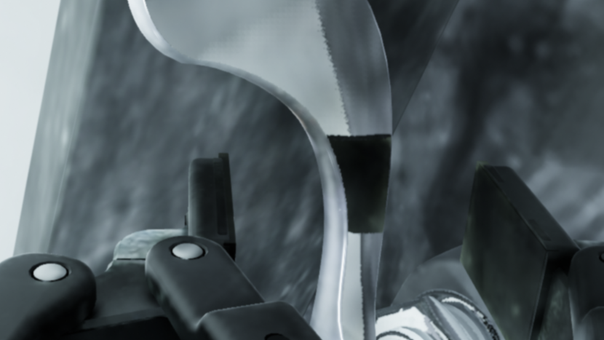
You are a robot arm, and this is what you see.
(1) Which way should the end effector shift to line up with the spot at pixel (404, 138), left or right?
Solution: right
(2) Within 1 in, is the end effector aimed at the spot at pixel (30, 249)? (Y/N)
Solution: N
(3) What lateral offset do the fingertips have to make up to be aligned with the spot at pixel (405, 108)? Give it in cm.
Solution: right 2.7
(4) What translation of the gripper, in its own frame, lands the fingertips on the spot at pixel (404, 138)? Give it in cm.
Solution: right 2.7 / down 1.3 / forward 6.8
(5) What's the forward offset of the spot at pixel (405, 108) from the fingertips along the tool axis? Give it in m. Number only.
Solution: 0.069
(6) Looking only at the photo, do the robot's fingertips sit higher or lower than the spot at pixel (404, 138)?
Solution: lower
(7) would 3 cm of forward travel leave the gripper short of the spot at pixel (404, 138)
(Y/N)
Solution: Y
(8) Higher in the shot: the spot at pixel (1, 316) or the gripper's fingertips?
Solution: the gripper's fingertips
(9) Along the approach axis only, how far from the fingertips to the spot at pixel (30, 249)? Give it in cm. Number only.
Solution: 2.9
